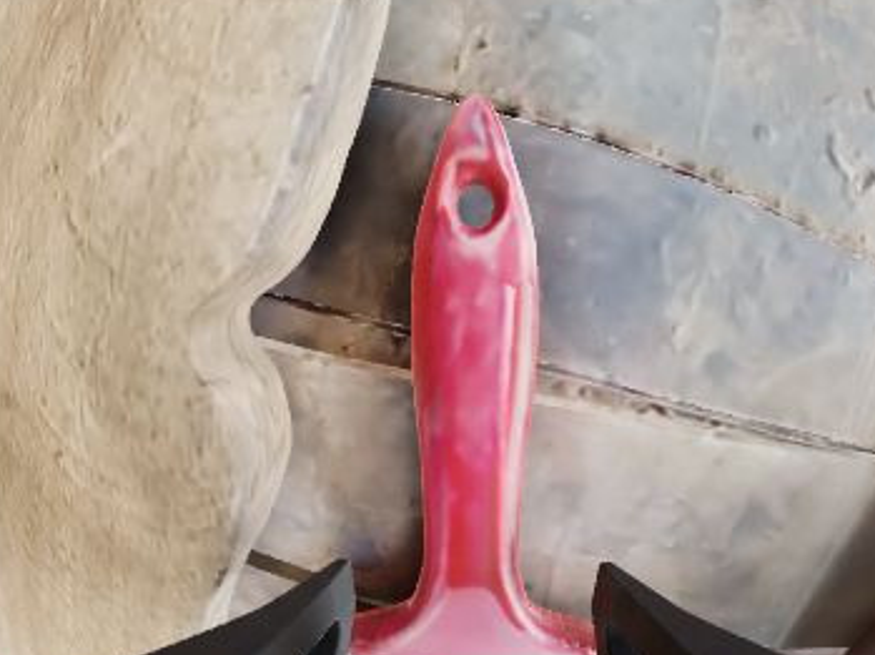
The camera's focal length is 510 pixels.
distance gripper fingertips→the surface at [735, 234]? Reply in plain English. -> My estimate: 10.6 cm.
how far left or right do the fingers have to go to be in line with the surface at [778, 555]
Reply in plain English. -> About 9.2 cm right.
Along the approach vector, what's the offset from the TCP to the surface at [778, 555]? Reply in plain English. -> 1.6 cm along the approach axis.
What's the gripper-frame vertical offset between the gripper's line and the surface at [778, 555]? Reply in plain English. -> Move 1.1 cm down.
